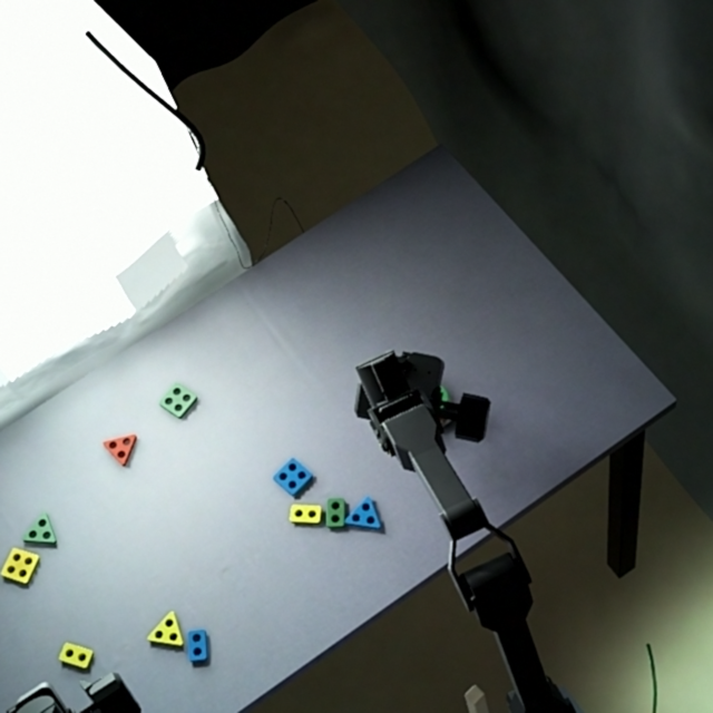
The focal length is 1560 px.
Operator: What's the range from the camera to the yellow triangle at (163, 626)? Roughly is fine. Tell me briefly.
Robot: Somewhere near 7 feet.
Operator: How far is the blue triangle at (365, 525) from me, looking through this camera? Roughly is fine. Tell me briefly.
Robot: 7 feet or so.
Operator: Estimate the camera's range to the green triangle at (27, 538). Roughly is fine. Tell me briefly.
Robot: Somewhere near 8 feet.
Operator: How far away from the viewer does the yellow square at (18, 566) sit? Roughly is fine. Tell me briefly.
Robot: It's 8 feet away.
Operator: please estimate depth for the blue square at (290, 475)
Roughly is fine. Tell me briefly.
Robot: The camera is 8 feet from the blue square at (290, 475).
